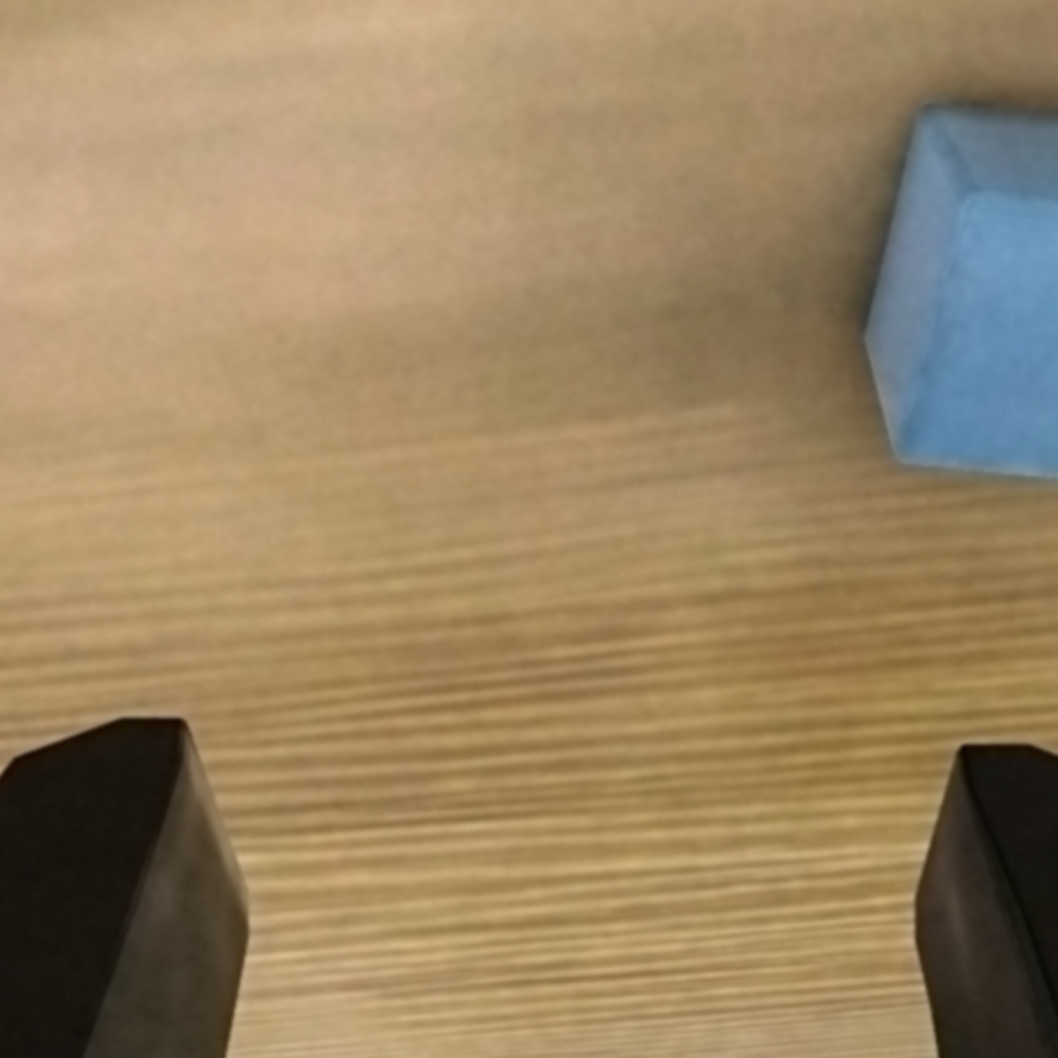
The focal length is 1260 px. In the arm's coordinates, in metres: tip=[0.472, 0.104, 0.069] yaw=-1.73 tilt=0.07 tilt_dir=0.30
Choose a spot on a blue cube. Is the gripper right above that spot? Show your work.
Blue cube: pixel (1024, 222)
Spot straight below the gripper: (611, 353)
Error right in the image ≈ 0.038 m
Error up in the image ≈ 0.027 m
Image right, in the arm's axes = (cos(yaw), sin(yaw)) = (cos(-1.73), sin(-1.73)) = (-0.159, -0.987)
Image up, in the arm's axes = (-sin(yaw), cos(yaw)) = (0.987, -0.159)
Move = error right × image right + error up × image up = 0.038 × (-0.159, -0.987) + 0.027 × (0.987, -0.159) = (0.021, -0.042) m
Target = tip + move = (0.472, 0.104) + (0.021, -0.042) = (0.493, 0.062) m
Distance to move = √(0.021² + (-0.042)²) = 0.047 m
Lined up (within 0.02 m)? 0.047 ≥ 0.02, so no
